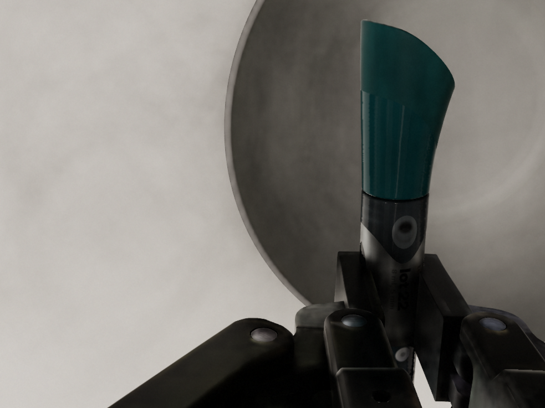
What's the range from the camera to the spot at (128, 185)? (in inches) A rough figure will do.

About 11 inches from the camera.

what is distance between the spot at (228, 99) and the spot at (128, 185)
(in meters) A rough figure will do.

Straight line: 0.10 meters.

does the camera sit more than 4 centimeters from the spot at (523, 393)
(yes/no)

Yes

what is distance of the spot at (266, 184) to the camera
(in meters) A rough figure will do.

Somewhere near 0.24 meters.

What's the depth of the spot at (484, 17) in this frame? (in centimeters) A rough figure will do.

Estimated at 25 centimeters.

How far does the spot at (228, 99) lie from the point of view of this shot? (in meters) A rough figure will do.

The spot at (228, 99) sits about 0.20 meters away.

